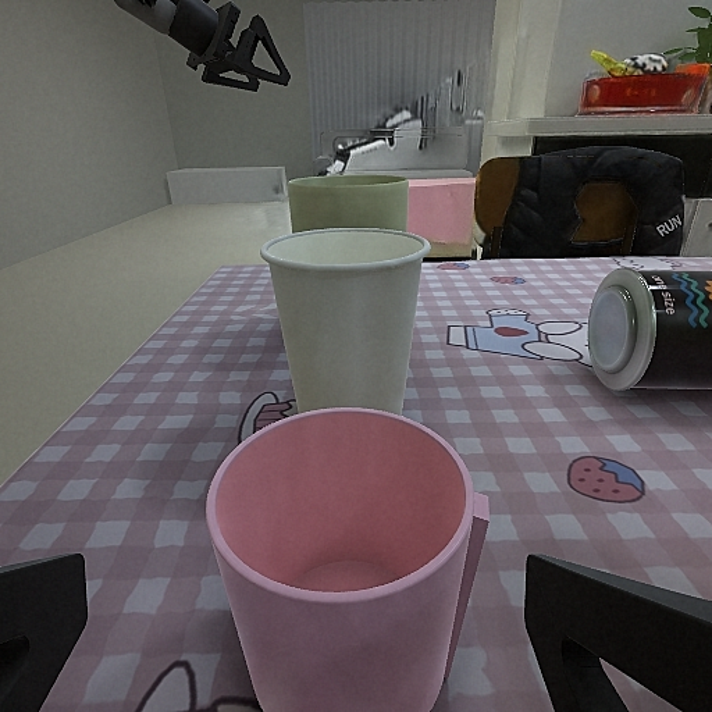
From where this photo was taken, how far away is the white paper cup at (367, 344)?
Answer: 18.2 cm
How far do you reckon the spot at pixel (302, 486) is from the white paper cup at (367, 344)?
Answer: 6.9 cm
The spot at pixel (302, 486) — depth?
Answer: 13.4 cm
Estimate how far from the lens the spot at pixel (351, 487) is.
Answer: 13.8 cm
What's the spatial distance between the spot at pixel (25, 616) and the spot at pixel (54, 654)?
Answer: 1.2 cm
Say the depth of the spot at pixel (403, 234).
Answer: 21.2 cm
Estimate depth: the spot at pixel (413, 540).
Answer: 13.5 cm
Please tell me the depth of the spot at pixel (25, 616) as seen from the camera.
Answer: 6.8 cm
